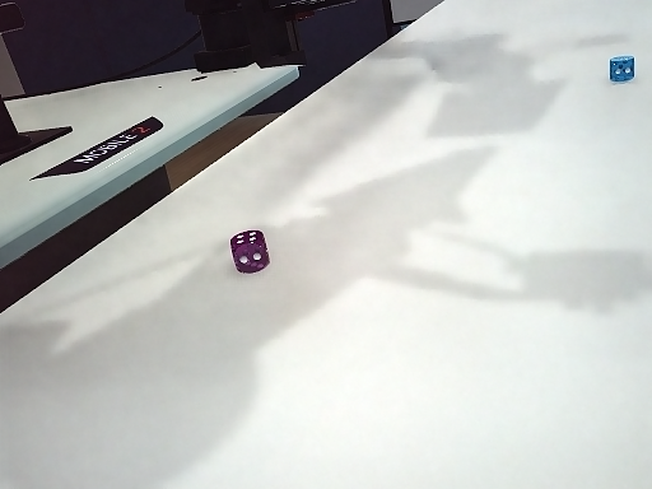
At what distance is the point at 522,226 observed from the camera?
0.216 m

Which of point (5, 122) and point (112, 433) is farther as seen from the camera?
point (5, 122)

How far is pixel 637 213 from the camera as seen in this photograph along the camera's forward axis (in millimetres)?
208

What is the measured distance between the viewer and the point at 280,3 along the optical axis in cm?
20.8

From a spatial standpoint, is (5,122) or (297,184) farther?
(5,122)

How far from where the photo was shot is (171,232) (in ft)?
0.918

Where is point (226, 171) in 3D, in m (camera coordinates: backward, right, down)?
(-0.350, -0.057, -0.042)

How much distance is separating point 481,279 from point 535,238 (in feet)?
0.100

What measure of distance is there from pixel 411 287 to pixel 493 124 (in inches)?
6.63

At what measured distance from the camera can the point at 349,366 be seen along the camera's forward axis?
0.164m

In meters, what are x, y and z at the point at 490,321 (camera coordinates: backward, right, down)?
(-0.169, 0.045, 0.021)

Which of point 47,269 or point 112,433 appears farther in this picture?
point 47,269

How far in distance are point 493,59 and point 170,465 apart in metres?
0.424

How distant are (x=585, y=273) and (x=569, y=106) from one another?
0.179 metres

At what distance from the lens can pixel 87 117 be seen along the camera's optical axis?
0.615 m

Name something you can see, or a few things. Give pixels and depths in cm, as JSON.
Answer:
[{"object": "blue die", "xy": [625, 68], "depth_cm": 34.8}, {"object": "purple die", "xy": [250, 248], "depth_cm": 22.0}]

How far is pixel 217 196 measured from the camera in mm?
312

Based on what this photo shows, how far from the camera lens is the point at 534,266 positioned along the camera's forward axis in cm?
19.0
